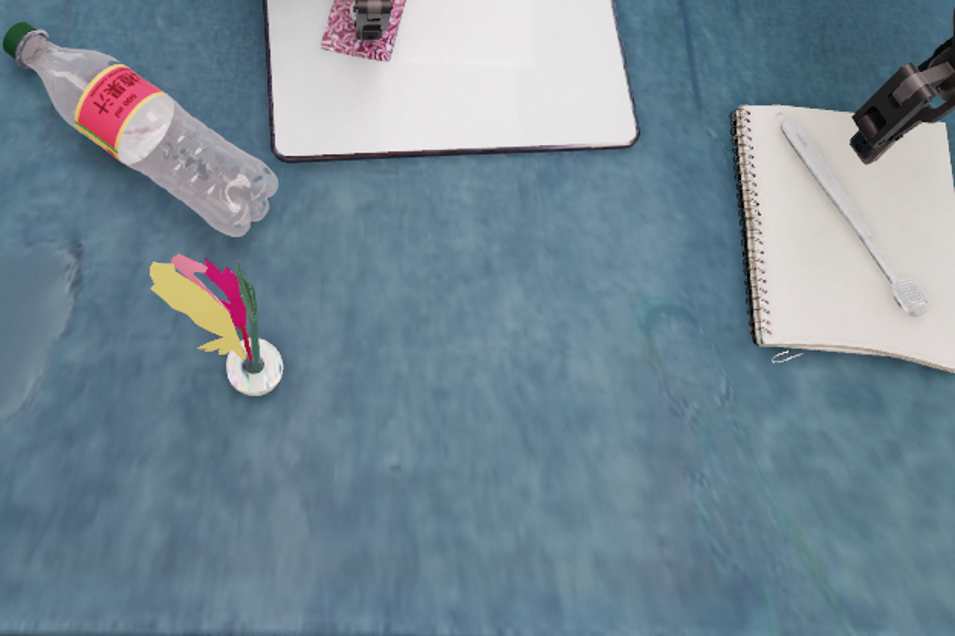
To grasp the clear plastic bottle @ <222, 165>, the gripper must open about 6.1cm.
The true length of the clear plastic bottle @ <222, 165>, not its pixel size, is 23.4cm.
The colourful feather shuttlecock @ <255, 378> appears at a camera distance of 75.7cm.
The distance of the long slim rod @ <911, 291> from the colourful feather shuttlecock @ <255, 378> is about 49.8cm.
